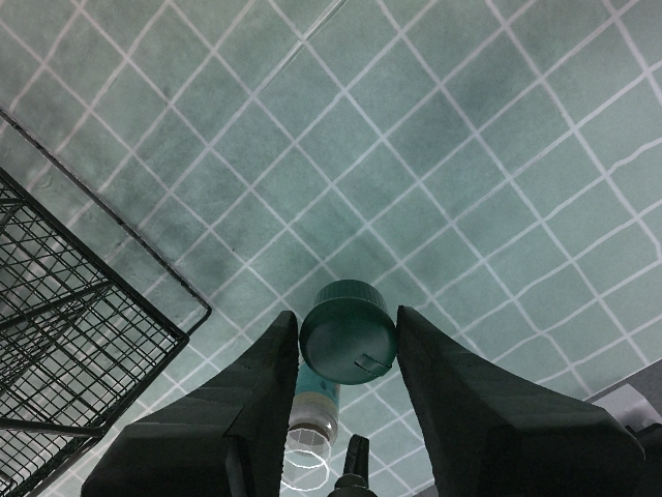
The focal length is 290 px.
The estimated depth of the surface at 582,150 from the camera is 19.1 cm.
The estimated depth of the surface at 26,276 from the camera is 25.6 cm.
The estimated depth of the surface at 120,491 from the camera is 4.5 cm.
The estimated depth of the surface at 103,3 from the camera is 19.1 cm.
